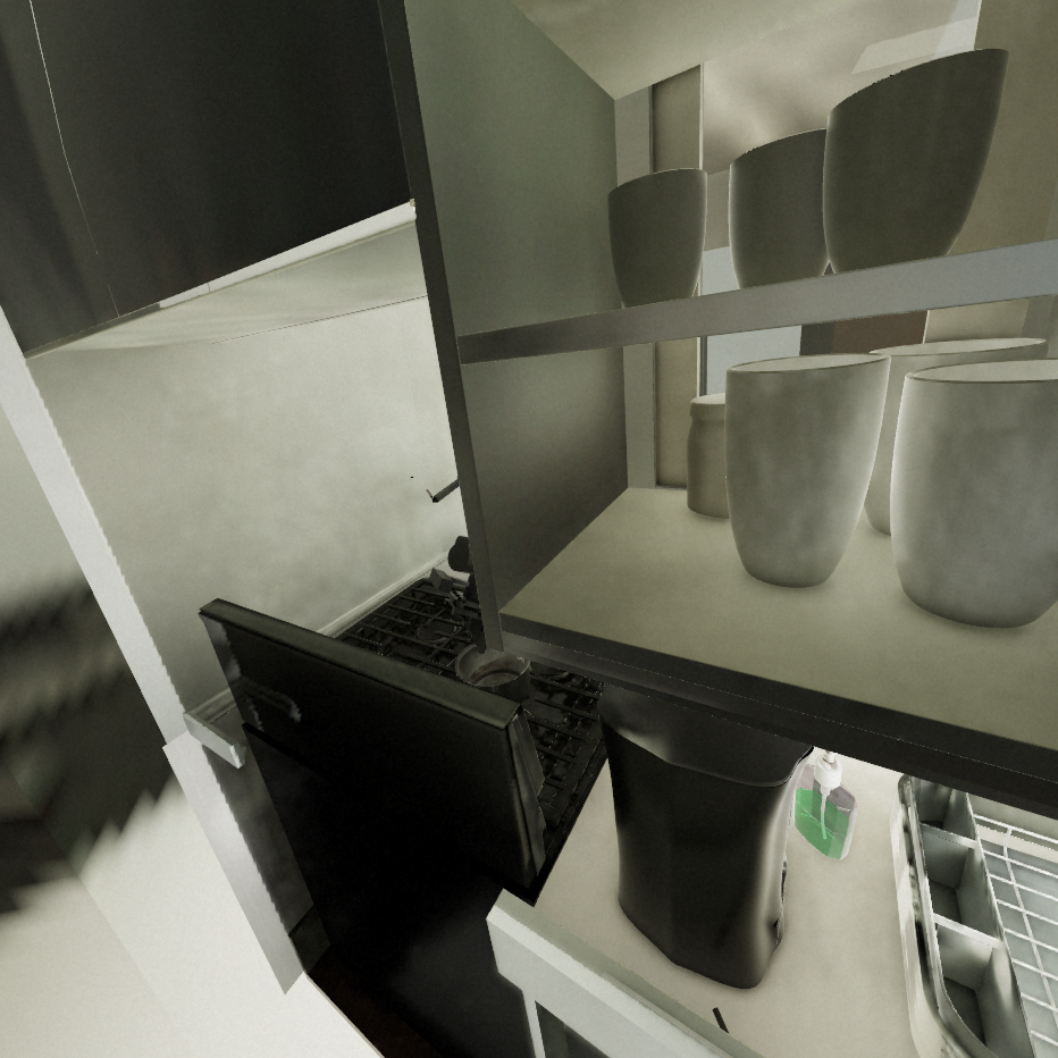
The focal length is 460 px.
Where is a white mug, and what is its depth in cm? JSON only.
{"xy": [971, 480], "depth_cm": 24.0}
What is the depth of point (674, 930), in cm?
51.4
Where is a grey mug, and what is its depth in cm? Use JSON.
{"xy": [930, 148], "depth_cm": 26.0}
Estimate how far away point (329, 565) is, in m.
1.29
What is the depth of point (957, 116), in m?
0.25
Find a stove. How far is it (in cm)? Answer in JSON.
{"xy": [562, 797], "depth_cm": 71.5}
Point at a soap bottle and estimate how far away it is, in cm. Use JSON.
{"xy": [816, 822], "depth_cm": 61.4}
